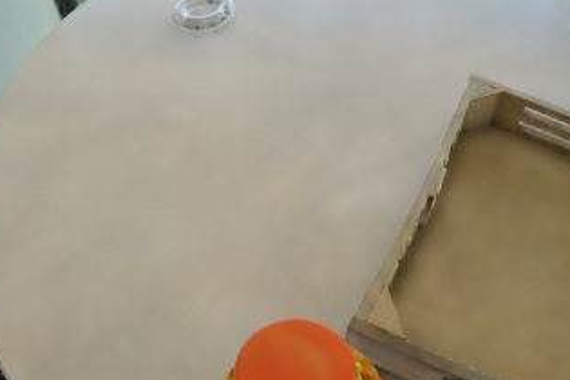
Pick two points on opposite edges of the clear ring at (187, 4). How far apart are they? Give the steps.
Physical size ≈ 8.2 cm
Opposite edges: (173, 21), (233, 1)
Size in pixels = √((233 - 173)² + (21 - 1)²) = 63 px
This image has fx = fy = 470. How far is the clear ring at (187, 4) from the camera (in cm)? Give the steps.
Distance = focal length × physical size / size in pixels = 470 × 8.2 / 63 = 61.2 cm
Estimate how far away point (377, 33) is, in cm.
57.2
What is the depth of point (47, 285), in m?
0.349
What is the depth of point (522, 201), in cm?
38.9
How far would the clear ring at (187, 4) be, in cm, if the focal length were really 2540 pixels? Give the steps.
Distance = focal length × physical size / size in pixels = 2540 × 8.2 / 63 = 330.6 cm
